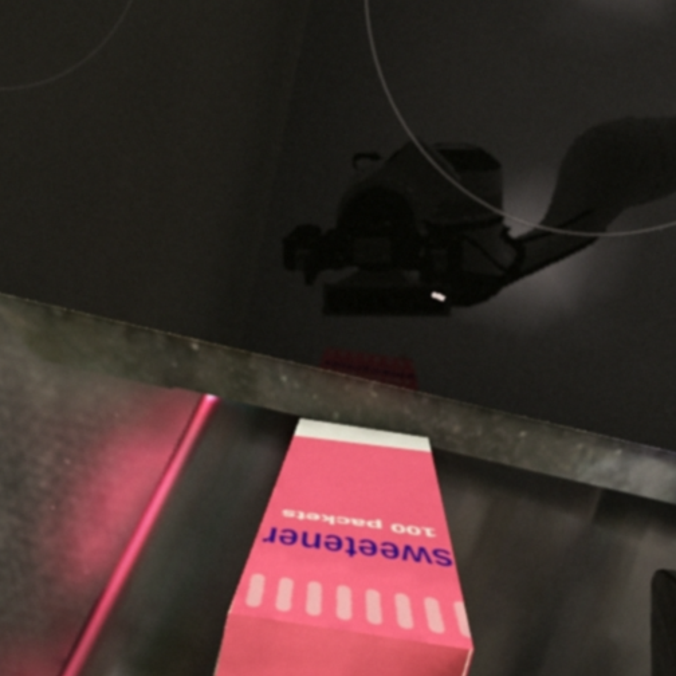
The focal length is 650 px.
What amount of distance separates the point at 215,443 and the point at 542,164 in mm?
196

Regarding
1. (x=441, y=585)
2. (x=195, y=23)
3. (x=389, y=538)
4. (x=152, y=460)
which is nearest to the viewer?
(x=441, y=585)

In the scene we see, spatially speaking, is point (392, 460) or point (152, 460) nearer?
point (392, 460)

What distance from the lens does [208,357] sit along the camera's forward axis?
305mm

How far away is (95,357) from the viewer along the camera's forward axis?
309mm

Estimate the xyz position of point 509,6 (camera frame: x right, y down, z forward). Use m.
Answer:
(0.069, -0.135, 0.260)

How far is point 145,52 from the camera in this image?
10.74 inches

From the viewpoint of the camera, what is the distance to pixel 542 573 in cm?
31.8

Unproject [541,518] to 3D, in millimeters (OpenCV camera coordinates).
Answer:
(98, 87, 312)

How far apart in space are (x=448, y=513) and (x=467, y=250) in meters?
0.128

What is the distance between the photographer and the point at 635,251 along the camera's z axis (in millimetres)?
277

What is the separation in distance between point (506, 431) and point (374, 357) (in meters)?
0.072

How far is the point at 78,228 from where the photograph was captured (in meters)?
0.290

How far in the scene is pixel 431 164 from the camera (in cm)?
27.5

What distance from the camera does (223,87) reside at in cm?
27.4

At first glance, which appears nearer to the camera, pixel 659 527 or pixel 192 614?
pixel 659 527

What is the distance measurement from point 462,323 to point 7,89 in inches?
8.72

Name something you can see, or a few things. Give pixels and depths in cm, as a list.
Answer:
- pink sweetener box (311, 623): 16.0 cm
